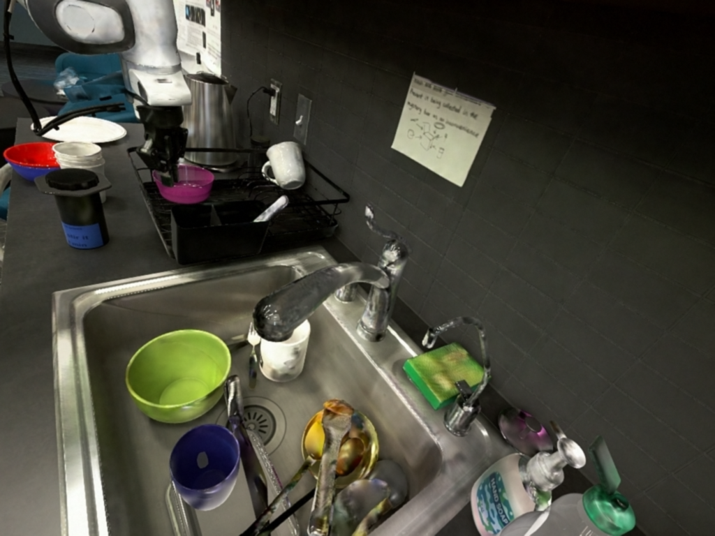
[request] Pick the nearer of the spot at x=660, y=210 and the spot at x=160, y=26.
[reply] the spot at x=660, y=210
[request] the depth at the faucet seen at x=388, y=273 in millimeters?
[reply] 524mm
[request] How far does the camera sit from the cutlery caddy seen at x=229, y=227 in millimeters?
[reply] 560mm
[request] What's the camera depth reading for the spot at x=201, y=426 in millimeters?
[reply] 445mm
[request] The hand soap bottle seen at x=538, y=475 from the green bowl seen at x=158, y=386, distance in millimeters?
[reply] 559mm
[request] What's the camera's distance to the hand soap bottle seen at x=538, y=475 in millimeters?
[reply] 327mm
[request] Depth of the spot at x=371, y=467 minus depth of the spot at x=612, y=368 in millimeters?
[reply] 83mm
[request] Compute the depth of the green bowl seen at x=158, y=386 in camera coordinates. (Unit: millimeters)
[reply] 570mm
